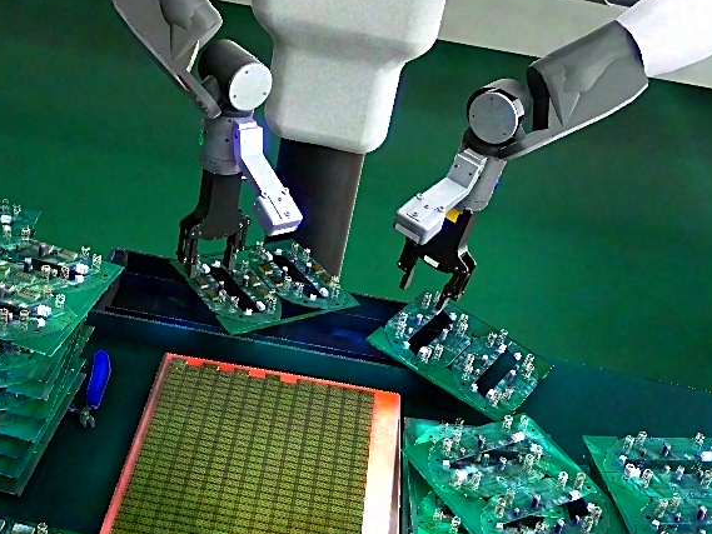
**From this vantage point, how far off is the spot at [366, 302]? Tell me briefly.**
Roughly 4.9 feet.

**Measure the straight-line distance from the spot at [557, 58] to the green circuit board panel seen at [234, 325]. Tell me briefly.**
roughly 1.6 feet

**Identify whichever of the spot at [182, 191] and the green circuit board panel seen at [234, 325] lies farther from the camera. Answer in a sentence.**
The spot at [182, 191] is more distant.

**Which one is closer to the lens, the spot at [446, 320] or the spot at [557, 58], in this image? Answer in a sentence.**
The closer one is the spot at [557, 58].

